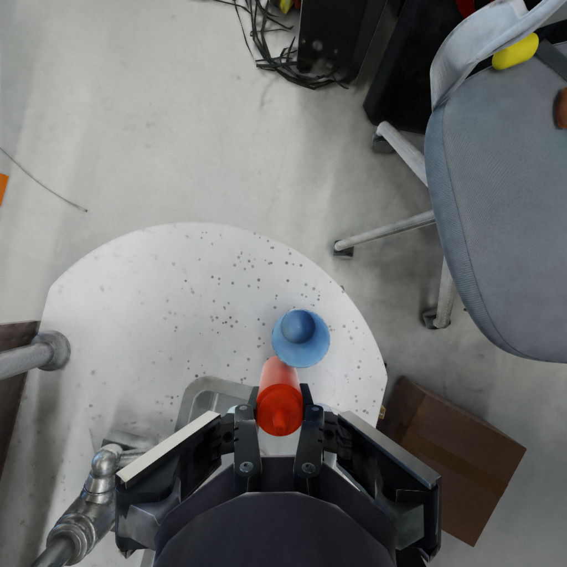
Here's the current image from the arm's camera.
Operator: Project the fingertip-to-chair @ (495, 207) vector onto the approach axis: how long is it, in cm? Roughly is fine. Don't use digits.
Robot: eighteen centimetres
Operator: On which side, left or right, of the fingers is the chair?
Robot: right
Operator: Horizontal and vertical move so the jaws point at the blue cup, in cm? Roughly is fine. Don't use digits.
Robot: right two centimetres and up three centimetres
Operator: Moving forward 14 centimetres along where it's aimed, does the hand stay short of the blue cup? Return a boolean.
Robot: false
